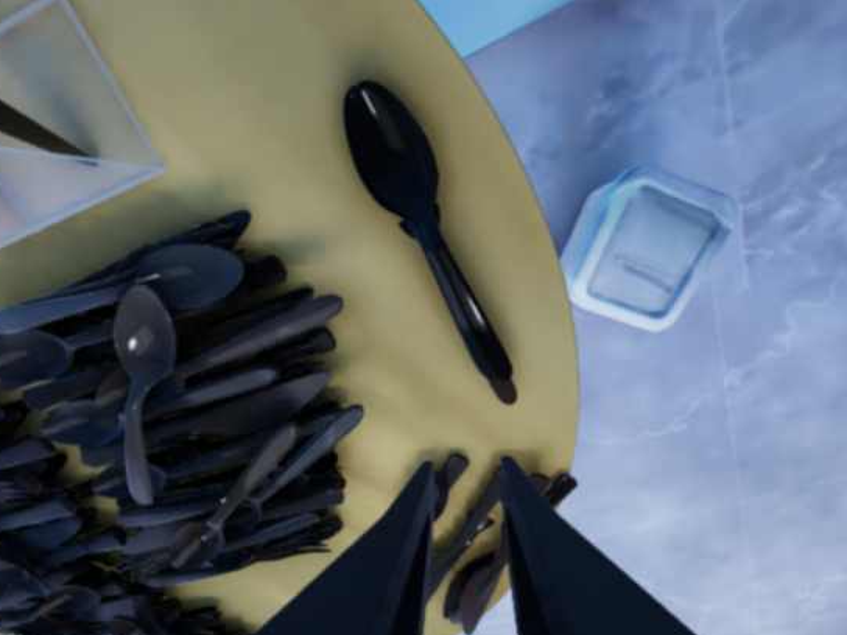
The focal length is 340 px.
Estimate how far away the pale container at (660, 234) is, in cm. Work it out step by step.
True size ≈ 26.4 cm
Edges: (578, 217), (704, 273)
Apparent size = sqrt((704 - 578)^2 + (273 - 217)^2) = 138 px
Distance from the camera = focal length * true size / apparent size = 340 * 26.4 / 138 = 65.0 cm
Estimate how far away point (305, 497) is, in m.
0.196
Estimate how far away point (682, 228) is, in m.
0.594
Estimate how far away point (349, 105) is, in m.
0.130
